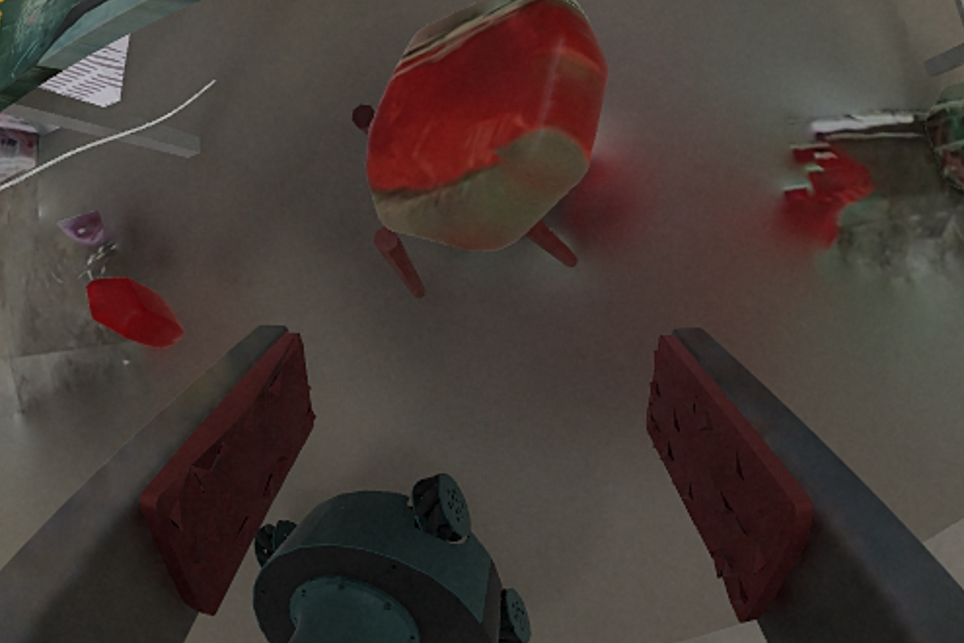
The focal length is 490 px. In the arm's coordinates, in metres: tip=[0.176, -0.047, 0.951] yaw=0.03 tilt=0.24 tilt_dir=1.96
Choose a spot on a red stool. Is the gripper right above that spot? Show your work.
Red stool: at (515, 137)
Spot straight below the gripper: (525, 258)
Error right in the image ~ -0.003 m
Error up in the image ~ 0.097 m
Image right, in the arm's axes = (cos(yaw), sin(yaw)) = (cos(0.03), sin(0.03)) = (1.000, 0.030)
Image up, in the arm's axes = (-sin(yaw), cos(yaw)) = (-0.030, 1.000)
Move = error right * image right + error up * image up = -0.003 * (1.000, 0.030) + 0.097 * (-0.030, 1.000) = (-0.006, 0.097) m
Target = tip + move = (0.176, -0.047) + (-0.006, 0.097) = (0.170, 0.050) m
Distance to move = sqrt((-0.006)**2 + 0.097**2) = 0.097 m
Lined up (within 0.02 m)? 0.097 >= 0.02, so no
